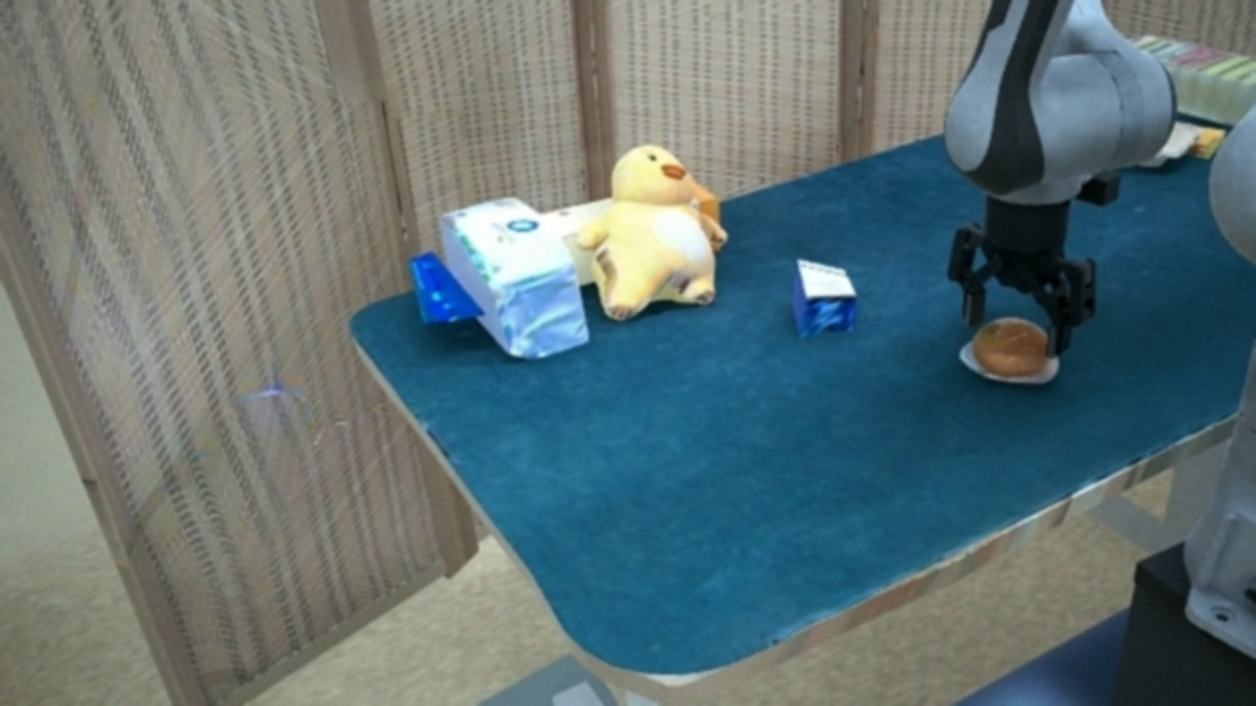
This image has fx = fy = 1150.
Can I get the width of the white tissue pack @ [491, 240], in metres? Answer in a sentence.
The width of the white tissue pack @ [491, 240] is about 0.18 m.
